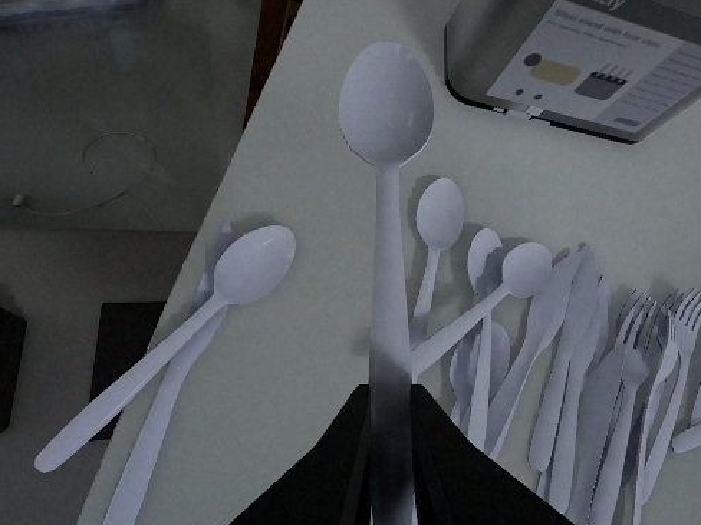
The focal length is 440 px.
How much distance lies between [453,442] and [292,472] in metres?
0.027

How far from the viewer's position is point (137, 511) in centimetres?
19.9

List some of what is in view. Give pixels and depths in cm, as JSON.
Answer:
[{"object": "white plastic knife", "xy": [601, 412], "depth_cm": 25.2}, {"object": "white plastic spoon", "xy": [379, 106], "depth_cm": 15.3}, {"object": "white plastic fork", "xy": [684, 360], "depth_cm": 27.1}]

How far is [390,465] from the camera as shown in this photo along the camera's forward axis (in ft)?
0.353

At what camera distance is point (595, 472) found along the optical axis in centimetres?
23.8

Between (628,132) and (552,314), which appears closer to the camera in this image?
(552,314)

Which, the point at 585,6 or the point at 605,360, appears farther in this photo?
the point at 605,360

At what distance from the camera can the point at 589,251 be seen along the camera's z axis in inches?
11.67

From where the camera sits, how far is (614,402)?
0.251m

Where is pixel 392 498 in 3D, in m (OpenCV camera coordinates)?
(0.010, 0.056, 0.106)

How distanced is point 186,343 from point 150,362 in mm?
17

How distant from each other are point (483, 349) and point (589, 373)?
0.083 meters

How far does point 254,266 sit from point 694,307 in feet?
0.964

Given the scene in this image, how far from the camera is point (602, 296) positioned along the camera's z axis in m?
0.290

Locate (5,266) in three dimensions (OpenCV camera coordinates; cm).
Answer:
(-51.4, 0.5, 71.3)

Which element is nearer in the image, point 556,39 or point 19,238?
point 556,39

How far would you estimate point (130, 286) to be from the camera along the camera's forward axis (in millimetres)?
742

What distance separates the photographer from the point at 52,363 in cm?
68.5
